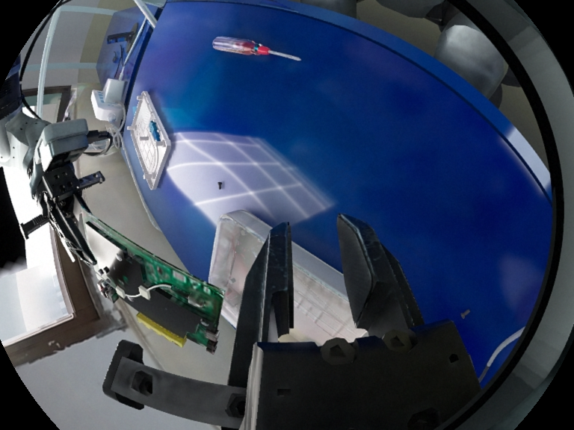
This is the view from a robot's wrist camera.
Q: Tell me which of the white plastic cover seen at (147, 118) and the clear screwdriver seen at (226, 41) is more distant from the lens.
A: white plastic cover
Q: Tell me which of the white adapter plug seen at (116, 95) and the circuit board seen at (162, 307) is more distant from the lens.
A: white adapter plug
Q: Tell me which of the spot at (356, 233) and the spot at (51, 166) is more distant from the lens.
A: spot at (51, 166)
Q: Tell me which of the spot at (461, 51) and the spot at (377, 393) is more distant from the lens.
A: spot at (461, 51)
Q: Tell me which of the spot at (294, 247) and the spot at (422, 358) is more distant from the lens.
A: spot at (294, 247)
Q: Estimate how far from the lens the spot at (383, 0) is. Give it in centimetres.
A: 15.4
